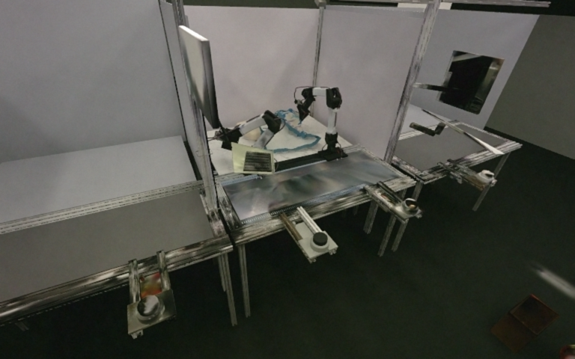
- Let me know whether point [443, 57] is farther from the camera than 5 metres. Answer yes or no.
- No.
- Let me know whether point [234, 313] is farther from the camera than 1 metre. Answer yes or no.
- Yes.
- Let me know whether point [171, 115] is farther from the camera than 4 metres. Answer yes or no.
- No.
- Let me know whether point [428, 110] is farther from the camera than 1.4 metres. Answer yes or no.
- Yes.
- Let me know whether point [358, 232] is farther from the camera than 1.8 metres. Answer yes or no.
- Yes.
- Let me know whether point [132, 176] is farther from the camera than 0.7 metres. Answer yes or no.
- Yes.
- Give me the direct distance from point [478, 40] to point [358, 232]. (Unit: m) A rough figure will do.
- 2.0 metres.
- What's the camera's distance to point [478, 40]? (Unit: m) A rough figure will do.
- 2.3 metres.
